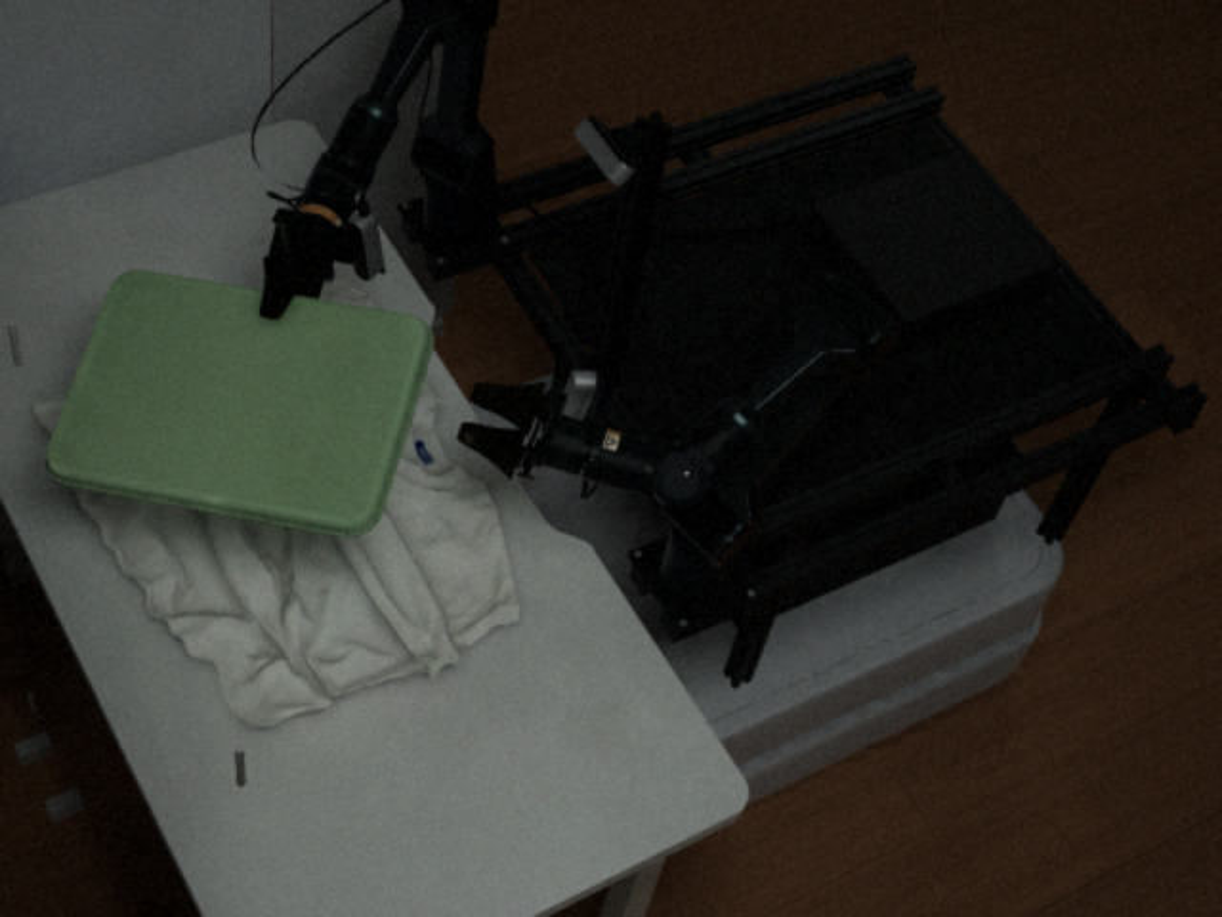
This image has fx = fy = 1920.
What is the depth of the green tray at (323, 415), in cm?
210.3
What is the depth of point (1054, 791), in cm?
307.0
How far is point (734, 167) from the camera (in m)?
2.67
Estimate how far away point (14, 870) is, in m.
2.77
